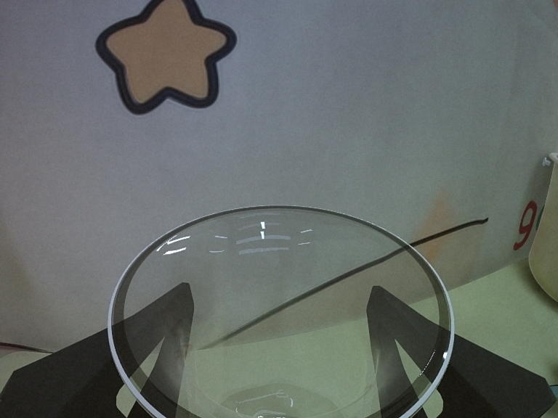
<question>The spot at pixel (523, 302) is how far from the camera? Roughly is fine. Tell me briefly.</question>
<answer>That's 27cm.</answer>
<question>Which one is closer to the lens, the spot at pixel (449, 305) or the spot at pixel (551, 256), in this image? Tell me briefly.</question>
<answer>Going with the spot at pixel (449, 305).</answer>
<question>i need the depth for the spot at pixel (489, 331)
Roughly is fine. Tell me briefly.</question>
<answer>I'd estimate 24cm.</answer>
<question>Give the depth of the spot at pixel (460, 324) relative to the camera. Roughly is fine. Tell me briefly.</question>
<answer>It's about 26cm away.</answer>
